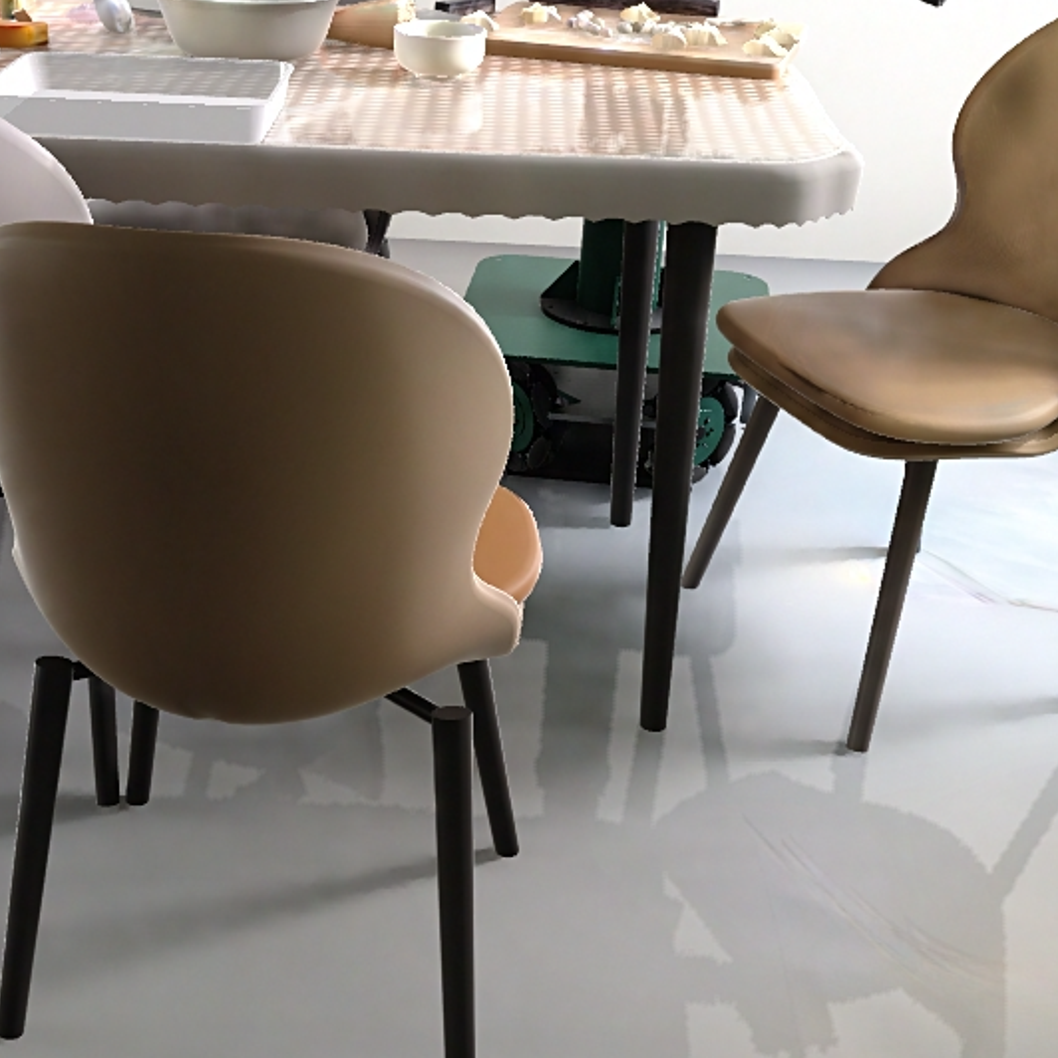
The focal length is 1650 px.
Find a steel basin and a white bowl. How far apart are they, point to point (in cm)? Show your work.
Steel basin: pixel (243, 26), depth ≈ 192.6 cm
White bowl: pixel (444, 58), depth ≈ 188.2 cm
Difference across the image ≈ 23.8 cm
Depth difference = 192.6 - 188.2 = 4.4 cm
Total distance = √(difference across the image² + depth difference²) = √(23.8² + 4.4²) = 24.2 cm
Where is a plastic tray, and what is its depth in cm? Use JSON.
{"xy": [52, 78], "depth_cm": 182.7}
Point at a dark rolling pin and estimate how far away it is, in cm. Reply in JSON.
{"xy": [617, 0], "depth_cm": 222.9}
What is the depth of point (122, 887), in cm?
176.6
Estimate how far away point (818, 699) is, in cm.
212.3
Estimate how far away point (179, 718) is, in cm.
205.4
